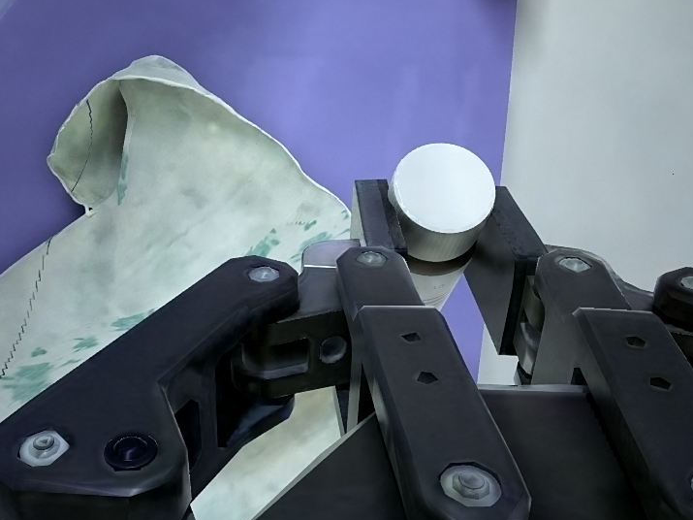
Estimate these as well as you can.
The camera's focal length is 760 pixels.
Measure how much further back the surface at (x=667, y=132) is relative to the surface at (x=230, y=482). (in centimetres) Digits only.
7.6

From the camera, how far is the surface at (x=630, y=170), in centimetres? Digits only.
33.0

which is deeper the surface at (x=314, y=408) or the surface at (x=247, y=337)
surface at (x=314, y=408)

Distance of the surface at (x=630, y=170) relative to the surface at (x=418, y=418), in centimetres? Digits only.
27.5

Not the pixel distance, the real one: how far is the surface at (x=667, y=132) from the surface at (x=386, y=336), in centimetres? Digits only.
28.0

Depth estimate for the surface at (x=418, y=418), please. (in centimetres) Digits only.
8.5

